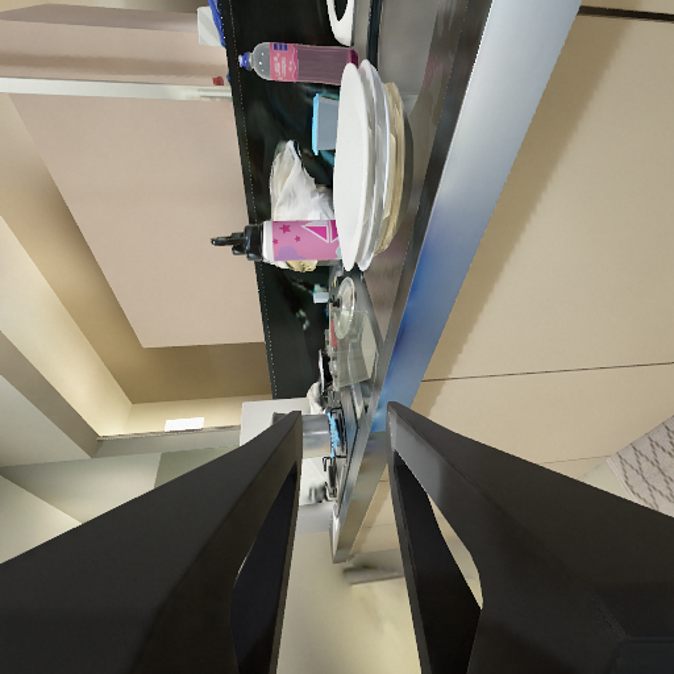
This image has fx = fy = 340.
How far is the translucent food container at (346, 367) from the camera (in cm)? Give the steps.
Real size ~ 14.5 cm
Opposite edges: (352, 309), (352, 383)
Apparent size = 383 - 309 = 74 px
Distance from the camera = focal length * real size / apparent size = 340 * 14.5 / 74 = 66.6 cm
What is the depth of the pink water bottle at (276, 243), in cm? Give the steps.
Real size ~ 6.8 cm
Opposite edges: (275, 221), (277, 261)
Apparent size = sqrt((277 - 275)**2 + (261 - 221)**2) = 40 px
Distance from the camera = focal length * real size / apparent size = 340 * 6.8 / 40 = 57.8 cm
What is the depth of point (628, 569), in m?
0.03
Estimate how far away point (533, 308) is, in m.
0.49
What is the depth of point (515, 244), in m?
0.40
